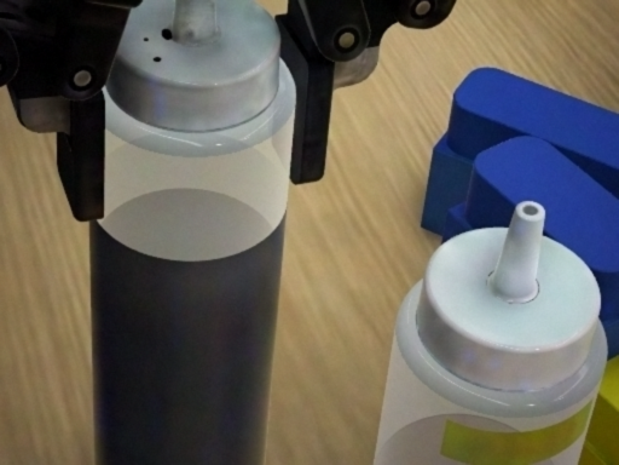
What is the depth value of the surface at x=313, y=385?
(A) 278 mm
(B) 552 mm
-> B
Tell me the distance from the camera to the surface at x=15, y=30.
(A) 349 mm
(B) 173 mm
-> A
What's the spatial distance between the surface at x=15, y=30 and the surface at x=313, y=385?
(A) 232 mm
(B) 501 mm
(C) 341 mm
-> A
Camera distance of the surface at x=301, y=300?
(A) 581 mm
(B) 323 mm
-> A
